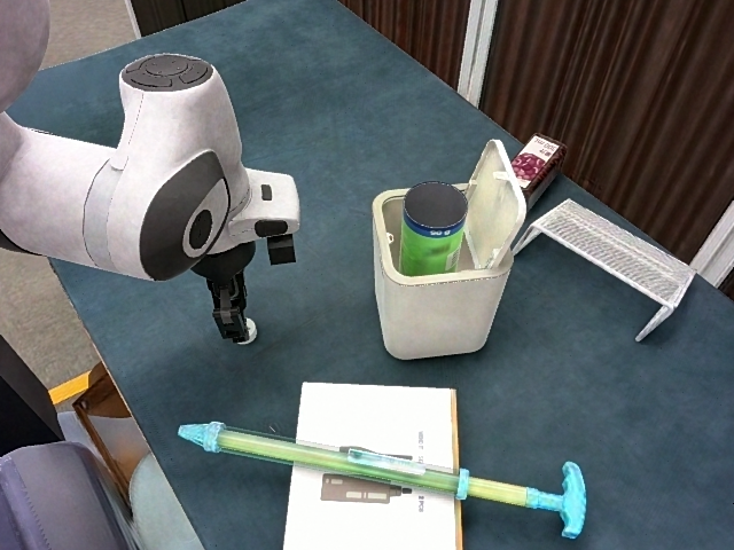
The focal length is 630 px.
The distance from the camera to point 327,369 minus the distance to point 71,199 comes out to 30.5 centimetres.
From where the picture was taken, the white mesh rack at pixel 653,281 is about 77.3 centimetres away.
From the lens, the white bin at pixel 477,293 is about 66.3 centimetres away.
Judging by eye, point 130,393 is 73.6 centimetres from the camera.
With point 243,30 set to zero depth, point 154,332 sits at -42.3 centimetres.
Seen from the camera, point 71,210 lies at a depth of 45.3 centimetres.
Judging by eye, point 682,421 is 71.8 centimetres from the camera.
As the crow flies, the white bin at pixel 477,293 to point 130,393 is 41.8 centimetres.
